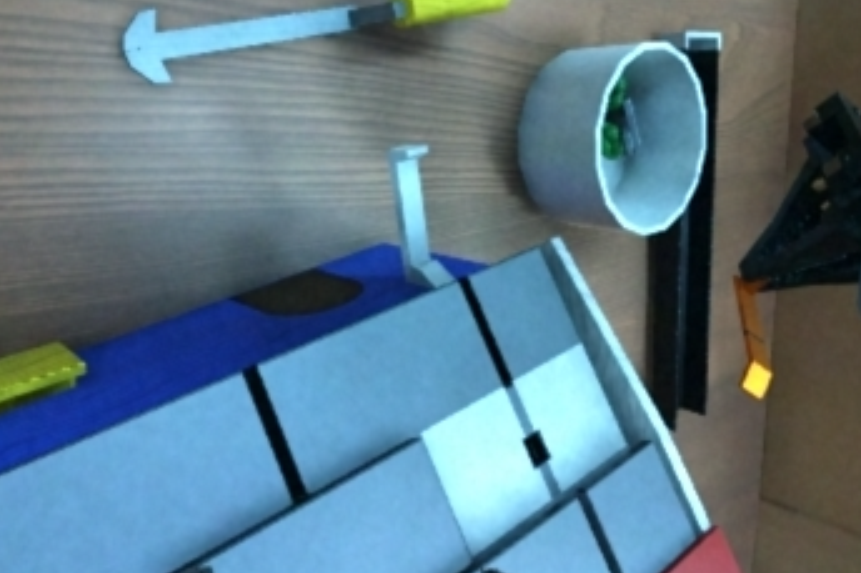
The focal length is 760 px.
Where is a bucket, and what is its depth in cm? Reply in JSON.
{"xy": [556, 173], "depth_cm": 55.2}
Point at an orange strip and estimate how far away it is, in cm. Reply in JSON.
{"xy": [759, 364], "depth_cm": 39.6}
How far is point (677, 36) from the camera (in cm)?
65.4
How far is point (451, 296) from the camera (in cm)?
34.1
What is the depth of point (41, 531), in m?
0.233
